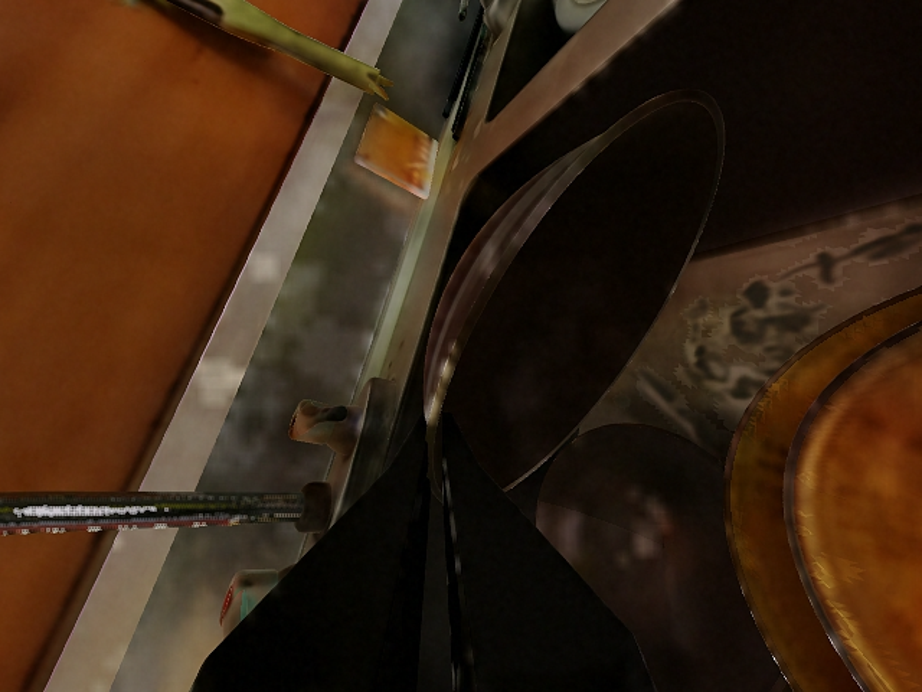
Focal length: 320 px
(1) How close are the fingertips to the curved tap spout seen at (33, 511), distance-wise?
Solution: About 7.0 inches.
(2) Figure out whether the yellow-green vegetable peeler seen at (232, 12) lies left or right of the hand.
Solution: Left.
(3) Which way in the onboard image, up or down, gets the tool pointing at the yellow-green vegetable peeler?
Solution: Up.
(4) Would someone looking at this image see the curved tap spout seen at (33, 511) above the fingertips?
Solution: No.
